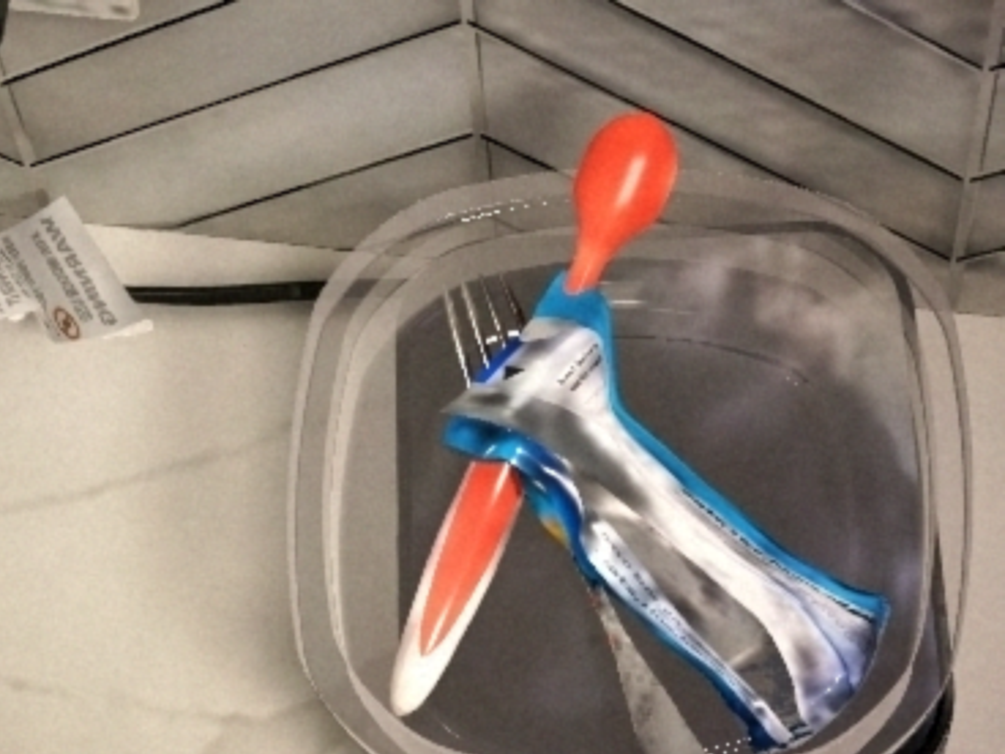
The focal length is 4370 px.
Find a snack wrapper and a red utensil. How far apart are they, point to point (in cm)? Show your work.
Snack wrapper: pixel (664, 572), depth ≈ 111.7 cm
Red utensil: pixel (482, 534), depth ≈ 112.5 cm
Gap across the image ≈ 4.7 cm
Depth gap = 112.5 − 111.7 = 0.8 cm
Total distance = √(gap across the image² + depth gap²) = √(4.7² + 0.8²) = 4.8 cm
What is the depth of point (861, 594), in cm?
112.4
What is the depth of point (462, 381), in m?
1.150
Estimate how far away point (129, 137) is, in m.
1.380
